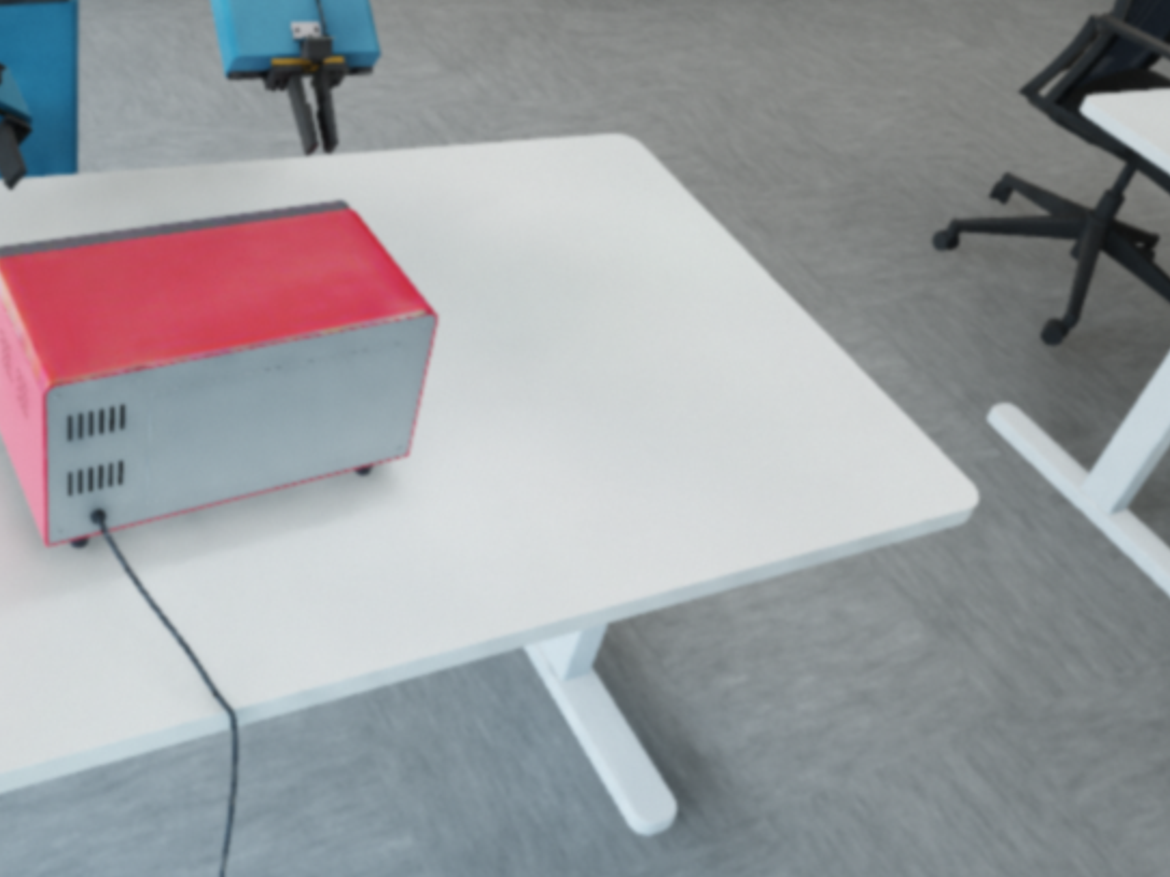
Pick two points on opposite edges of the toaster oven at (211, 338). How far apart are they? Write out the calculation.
Real span: about 24.6 cm
Edges: (195, 219), (233, 499)
Apparent span = sqrt((233 - 195)^2 + (499 - 219)^2) = 283 px
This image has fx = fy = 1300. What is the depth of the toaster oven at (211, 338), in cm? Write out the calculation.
Depth = focal length * real span / apparent span = 1300 * 24.6 / 283 = 113.0 cm
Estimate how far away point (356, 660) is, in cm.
105.7
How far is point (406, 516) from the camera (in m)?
1.194
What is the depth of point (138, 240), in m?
1.105
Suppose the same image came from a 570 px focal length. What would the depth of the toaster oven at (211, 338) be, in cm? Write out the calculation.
Depth = focal length * real span / apparent span = 570 * 24.6 / 283 = 49.5 cm
